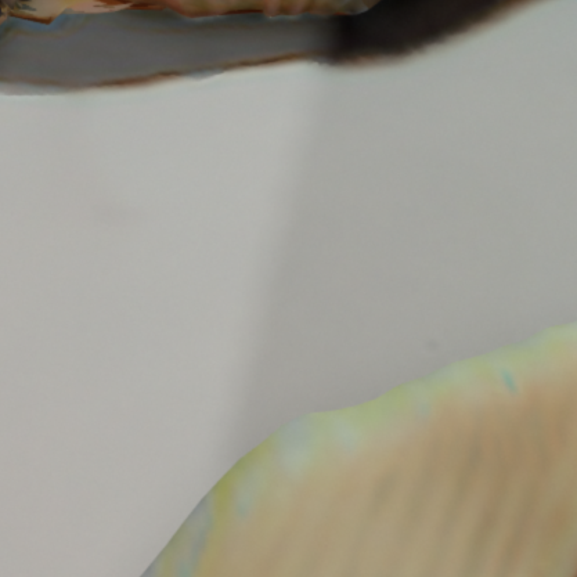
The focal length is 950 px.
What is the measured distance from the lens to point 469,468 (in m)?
0.109

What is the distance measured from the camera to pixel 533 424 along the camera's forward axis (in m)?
0.109

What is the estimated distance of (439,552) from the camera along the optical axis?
0.355ft

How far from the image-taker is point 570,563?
0.352ft

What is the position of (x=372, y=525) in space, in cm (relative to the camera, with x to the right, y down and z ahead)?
(1.0, 2.7, 10.9)

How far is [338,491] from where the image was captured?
0.361 ft

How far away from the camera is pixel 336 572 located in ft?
0.353

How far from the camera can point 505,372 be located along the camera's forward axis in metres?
0.113

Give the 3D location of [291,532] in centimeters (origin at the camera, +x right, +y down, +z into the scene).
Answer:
(0.0, 2.8, 10.9)

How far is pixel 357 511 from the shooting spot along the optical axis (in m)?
0.110

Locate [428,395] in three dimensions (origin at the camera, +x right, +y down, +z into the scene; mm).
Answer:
(17, 13, 114)

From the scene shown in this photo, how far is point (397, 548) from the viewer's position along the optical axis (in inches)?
4.26
